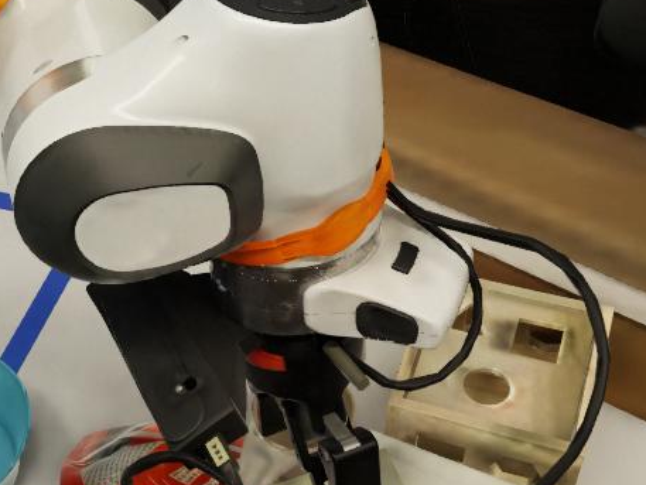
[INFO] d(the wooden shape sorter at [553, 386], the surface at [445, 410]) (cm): 8.4
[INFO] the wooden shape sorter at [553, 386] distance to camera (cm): 86.7
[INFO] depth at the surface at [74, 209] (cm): 48.4
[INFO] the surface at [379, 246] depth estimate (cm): 58.6
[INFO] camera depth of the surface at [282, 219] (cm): 53.9
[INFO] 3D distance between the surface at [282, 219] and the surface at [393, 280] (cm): 6.9
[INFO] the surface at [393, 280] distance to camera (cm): 57.2
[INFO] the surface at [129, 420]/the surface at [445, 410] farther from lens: surface at [129, 420]
